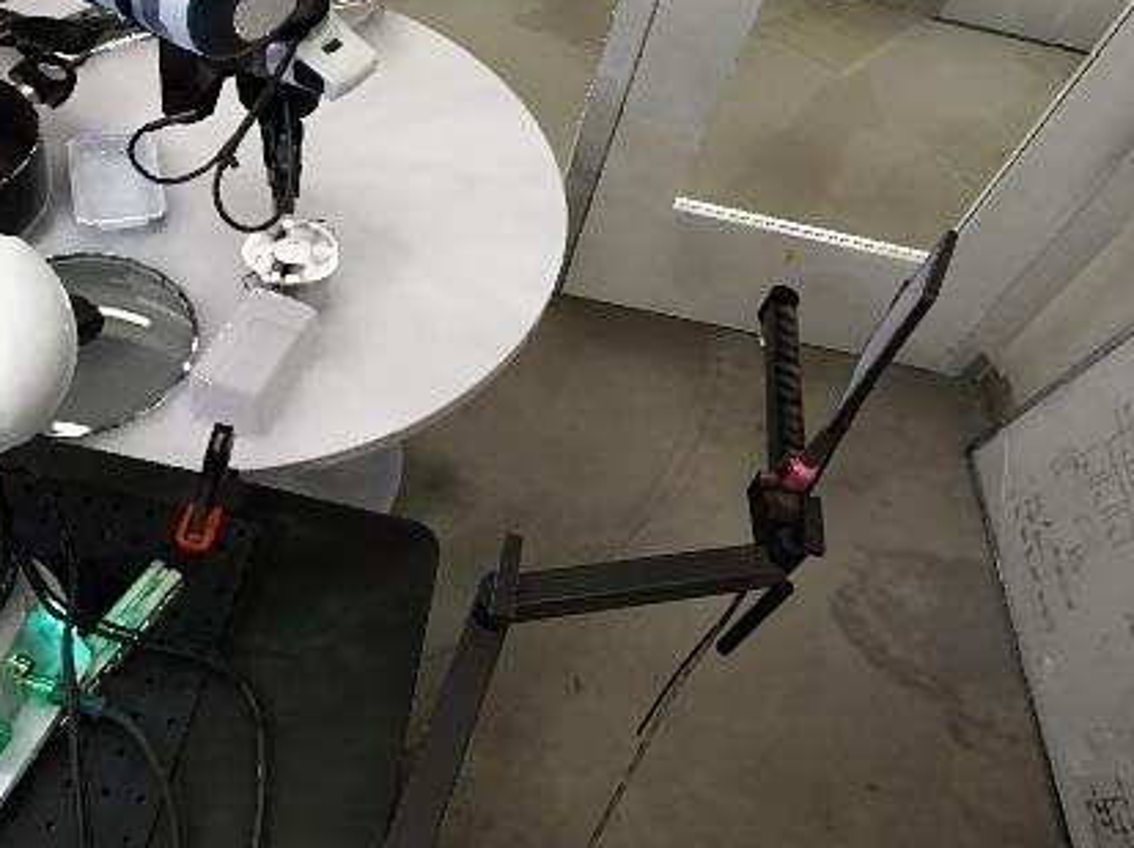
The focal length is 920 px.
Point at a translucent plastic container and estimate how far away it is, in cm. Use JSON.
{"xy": [237, 374], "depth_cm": 90.9}
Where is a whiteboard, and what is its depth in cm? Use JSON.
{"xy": [1127, 640], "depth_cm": 153.6}
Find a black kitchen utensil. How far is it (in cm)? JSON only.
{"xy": [39, 37], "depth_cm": 124.3}
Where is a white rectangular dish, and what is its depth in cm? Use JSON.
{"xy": [102, 157], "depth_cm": 115.2}
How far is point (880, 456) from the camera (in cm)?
198.5
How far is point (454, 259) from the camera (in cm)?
114.9
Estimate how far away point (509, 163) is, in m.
1.285
